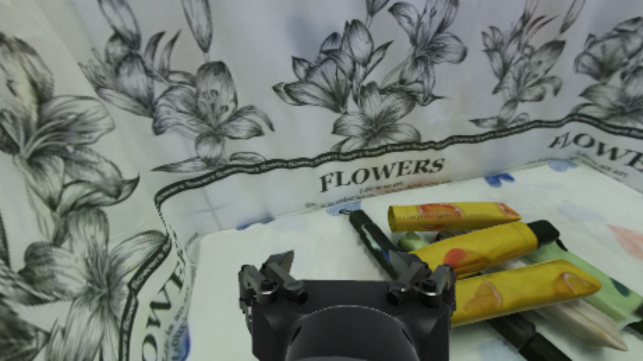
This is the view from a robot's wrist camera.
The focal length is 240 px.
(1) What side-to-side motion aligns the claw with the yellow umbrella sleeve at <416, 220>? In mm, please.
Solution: 134 millimetres to the right to line up with the yellow umbrella sleeve at <416, 220>.
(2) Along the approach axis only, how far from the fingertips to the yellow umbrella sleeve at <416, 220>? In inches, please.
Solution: Estimated 7.5 inches.
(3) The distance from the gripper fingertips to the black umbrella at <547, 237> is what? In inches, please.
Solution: Around 14.6 inches to the black umbrella at <547, 237>.
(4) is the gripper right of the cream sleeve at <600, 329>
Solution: no
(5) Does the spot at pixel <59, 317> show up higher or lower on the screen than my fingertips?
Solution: The spot at pixel <59, 317> is lower in the image.
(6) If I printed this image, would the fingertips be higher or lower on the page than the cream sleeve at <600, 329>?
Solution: The fingertips are higher in the image.
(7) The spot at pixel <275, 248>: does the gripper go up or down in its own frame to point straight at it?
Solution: In the tool frame, pointing straight at the spot at pixel <275, 248> requires the gripper to move down.
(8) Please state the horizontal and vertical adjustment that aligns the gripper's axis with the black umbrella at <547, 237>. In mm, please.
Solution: To line the gripper up with the black umbrella at <547, 237> in its own frame, it should move 328 millimetres to the right and 26 millimetres down.
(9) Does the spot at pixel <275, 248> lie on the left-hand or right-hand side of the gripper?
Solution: The answer is left.
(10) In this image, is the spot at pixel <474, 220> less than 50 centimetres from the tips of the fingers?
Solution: yes
